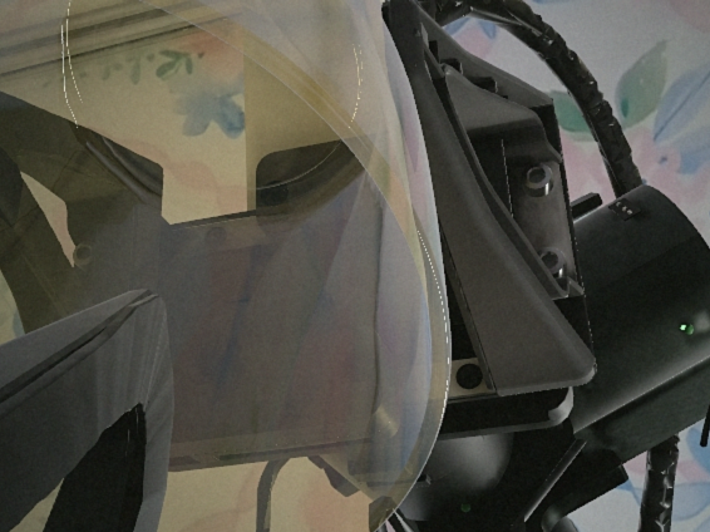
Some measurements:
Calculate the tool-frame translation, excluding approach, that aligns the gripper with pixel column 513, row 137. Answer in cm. Aligning the claw with pixel column 513, row 137 in the gripper's own frame takes 2.0 centimeters to the right and 1.4 centimeters down.
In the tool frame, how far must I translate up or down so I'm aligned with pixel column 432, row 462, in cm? It's 11.1 centimeters down in the gripper's frame.
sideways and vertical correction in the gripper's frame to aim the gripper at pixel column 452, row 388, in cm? You'd move 0.8 centimeters to the right and 6.6 centimeters down.
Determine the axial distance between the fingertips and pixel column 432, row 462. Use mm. About 111 millimeters along the axis.
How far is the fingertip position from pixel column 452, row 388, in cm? 10.6 centimeters, roughly.
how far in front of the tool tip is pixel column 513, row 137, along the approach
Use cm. Estimated 9.9 centimeters.
